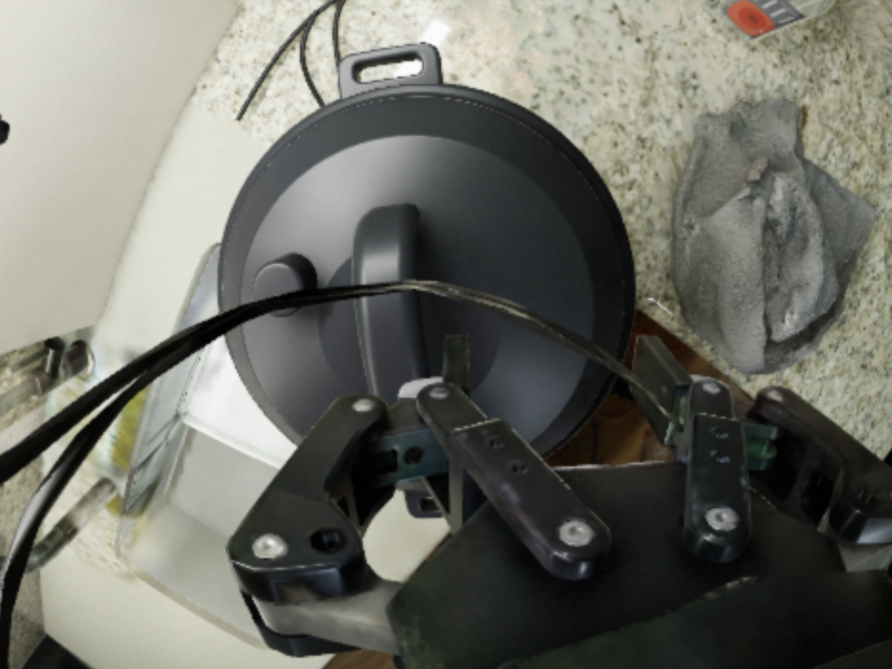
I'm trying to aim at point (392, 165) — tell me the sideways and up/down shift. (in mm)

Left 67 millimeters, up 60 millimeters

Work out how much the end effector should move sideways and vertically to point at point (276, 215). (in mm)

Left 135 millimeters, up 37 millimeters

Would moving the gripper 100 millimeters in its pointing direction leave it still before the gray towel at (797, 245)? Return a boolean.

True

